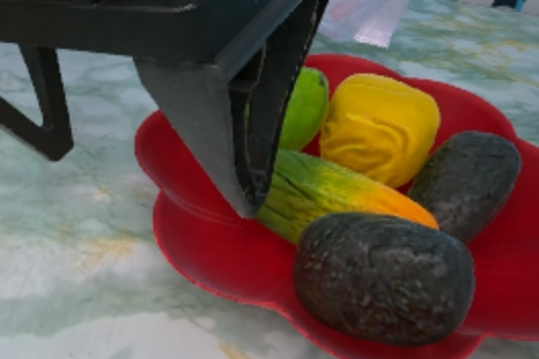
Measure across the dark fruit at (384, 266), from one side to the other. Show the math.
Actual span ≈ 5.6 cm
Edge pixels: (370, 340), (395, 216)
Span in pixels = √((395 - 370)² + (340 - 216)²) = 126 px
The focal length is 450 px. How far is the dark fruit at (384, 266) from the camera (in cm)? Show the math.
Depth = focal length · actual span / span in pixels = 450 · 5.6 / 126 = 20.0 cm
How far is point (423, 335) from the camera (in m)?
0.19
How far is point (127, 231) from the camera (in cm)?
27.6
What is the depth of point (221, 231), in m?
0.26
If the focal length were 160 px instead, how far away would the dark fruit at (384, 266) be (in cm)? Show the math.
Depth = focal length · actual span / span in pixels = 160 · 5.6 / 126 = 7.1 cm
